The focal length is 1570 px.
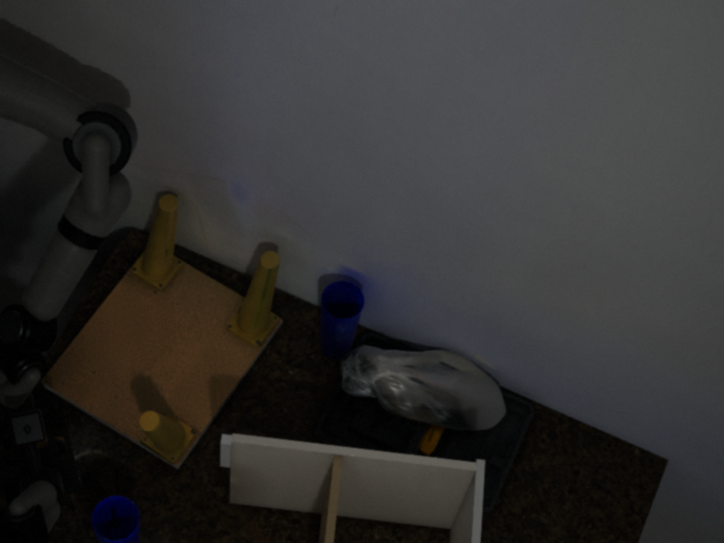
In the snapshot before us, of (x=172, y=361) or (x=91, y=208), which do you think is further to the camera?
(x=172, y=361)

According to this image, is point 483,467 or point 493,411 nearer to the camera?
point 483,467

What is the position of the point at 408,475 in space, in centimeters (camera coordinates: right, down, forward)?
(6.4, 27.9, 214.6)

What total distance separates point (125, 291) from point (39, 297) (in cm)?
37.0

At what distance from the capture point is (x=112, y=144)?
78.97 inches

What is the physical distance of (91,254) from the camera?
207.2 cm

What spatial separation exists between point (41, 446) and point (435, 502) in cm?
55.6

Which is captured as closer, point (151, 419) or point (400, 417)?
point (151, 419)

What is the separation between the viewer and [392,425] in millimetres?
2377

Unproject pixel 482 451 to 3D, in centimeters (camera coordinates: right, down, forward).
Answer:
(18.2, 27.1, 237.1)

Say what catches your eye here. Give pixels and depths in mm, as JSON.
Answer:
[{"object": "square tan board", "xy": [145, 376], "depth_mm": 2378}, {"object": "blue cup", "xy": [346, 311], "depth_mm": 2396}]

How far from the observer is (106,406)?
2.350 meters

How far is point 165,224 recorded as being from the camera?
2363 mm

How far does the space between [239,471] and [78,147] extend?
0.513 m

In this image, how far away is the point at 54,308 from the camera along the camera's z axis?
6.855 ft

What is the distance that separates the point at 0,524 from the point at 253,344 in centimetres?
54.7

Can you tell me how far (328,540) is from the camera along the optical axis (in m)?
2.048

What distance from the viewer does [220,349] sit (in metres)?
2.411
